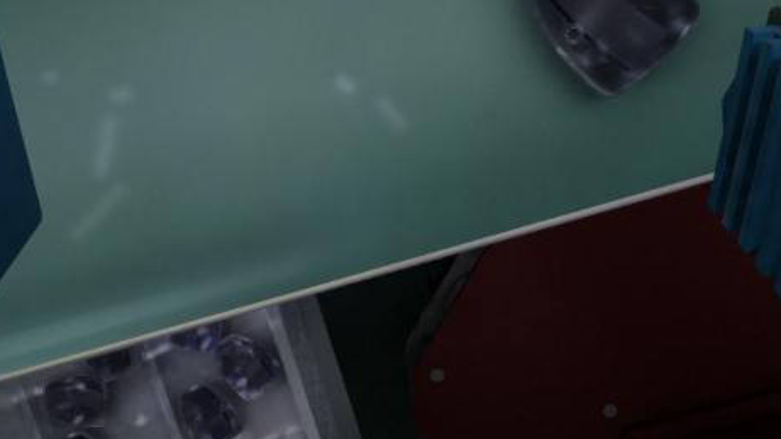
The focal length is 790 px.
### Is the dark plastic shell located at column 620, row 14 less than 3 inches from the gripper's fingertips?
no

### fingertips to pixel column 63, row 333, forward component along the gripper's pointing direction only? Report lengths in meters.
0.107 meters

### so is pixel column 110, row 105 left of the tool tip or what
yes

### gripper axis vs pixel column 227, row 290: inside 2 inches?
no

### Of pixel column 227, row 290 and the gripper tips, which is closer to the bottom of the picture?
pixel column 227, row 290

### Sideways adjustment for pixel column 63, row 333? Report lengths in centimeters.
left 8.8 centimeters

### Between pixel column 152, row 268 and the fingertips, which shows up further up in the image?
the fingertips

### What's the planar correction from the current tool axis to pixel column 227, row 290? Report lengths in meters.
left 0.040 meters, down 0.101 meters

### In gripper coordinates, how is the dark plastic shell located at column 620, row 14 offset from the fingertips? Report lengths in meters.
right 0.068 meters, down 0.025 meters, forward 0.132 meters

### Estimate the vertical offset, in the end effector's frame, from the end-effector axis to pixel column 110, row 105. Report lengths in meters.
down 0.051 meters

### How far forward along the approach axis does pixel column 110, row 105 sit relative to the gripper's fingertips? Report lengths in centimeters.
13.1 centimeters

